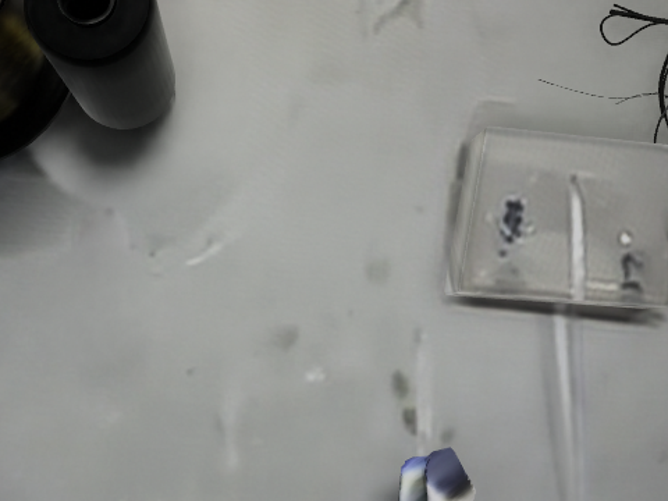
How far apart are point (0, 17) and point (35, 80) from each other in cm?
3.6

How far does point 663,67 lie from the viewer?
0.790ft

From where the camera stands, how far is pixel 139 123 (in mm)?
216

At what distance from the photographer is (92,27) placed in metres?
0.17

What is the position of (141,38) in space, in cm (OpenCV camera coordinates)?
(-4.3, -4.7, 17.0)

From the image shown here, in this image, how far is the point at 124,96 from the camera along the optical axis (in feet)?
0.63

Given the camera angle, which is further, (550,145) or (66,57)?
(550,145)

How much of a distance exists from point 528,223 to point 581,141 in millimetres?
28

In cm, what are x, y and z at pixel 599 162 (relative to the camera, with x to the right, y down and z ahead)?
(7.3, -2.5, 21.8)

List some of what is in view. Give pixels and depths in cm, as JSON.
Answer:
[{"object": "small clear box", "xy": [608, 234], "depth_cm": 21.6}]

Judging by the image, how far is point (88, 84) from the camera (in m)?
0.18

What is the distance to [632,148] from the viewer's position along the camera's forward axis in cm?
22.0

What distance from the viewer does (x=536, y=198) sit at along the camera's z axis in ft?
0.71

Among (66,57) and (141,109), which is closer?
(66,57)

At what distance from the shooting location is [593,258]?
0.706 ft

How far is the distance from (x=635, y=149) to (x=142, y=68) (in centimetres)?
13.6

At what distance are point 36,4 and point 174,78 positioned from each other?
5.7 centimetres
